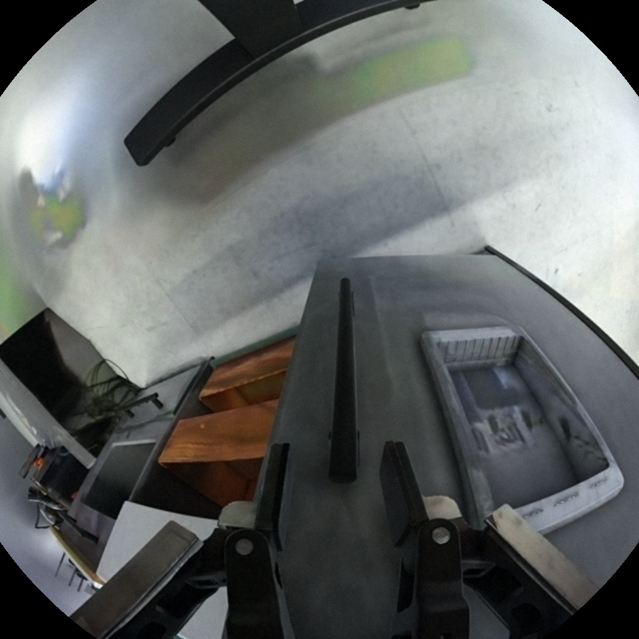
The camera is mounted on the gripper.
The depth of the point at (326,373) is 19.6 cm.
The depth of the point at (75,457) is 61.3 cm.
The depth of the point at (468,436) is 12.1 cm.
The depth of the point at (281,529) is 6.3 cm.
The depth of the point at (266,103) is 34.9 cm.
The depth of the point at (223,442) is 33.8 cm.
